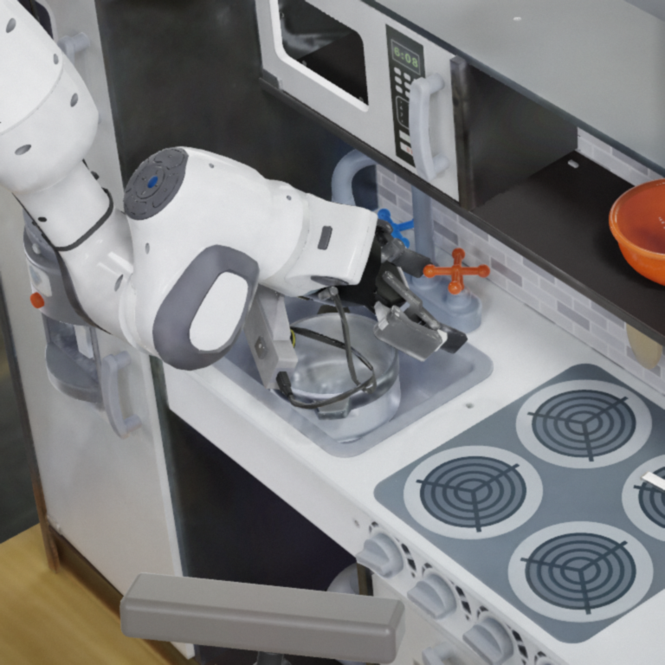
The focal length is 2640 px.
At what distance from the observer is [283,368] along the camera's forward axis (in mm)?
2249

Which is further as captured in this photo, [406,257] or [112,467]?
[112,467]

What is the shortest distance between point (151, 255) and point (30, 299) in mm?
418

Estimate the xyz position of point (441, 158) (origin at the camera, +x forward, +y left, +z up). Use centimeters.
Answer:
(218.9, -9.0, 14.4)

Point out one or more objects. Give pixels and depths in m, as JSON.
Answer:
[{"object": "orange cross-shaped tap handle", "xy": [456, 277], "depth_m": 2.372}, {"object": "hob knob", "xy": [428, 589], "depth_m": 2.216}]

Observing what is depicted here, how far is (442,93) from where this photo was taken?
2.152m

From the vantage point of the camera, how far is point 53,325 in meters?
2.640

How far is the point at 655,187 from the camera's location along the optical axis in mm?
2122

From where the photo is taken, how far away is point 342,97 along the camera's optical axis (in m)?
2.285

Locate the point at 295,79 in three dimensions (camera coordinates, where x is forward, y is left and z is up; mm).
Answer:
(2334, 33, 224)

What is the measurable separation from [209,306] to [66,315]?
408 mm

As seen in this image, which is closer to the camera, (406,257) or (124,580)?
(406,257)

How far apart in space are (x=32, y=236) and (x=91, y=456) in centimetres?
28.4

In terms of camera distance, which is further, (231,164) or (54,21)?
(54,21)

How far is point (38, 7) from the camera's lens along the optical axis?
233.3 cm

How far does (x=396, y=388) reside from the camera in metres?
2.417

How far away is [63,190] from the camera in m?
2.187

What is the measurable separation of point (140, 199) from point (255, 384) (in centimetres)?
27.9
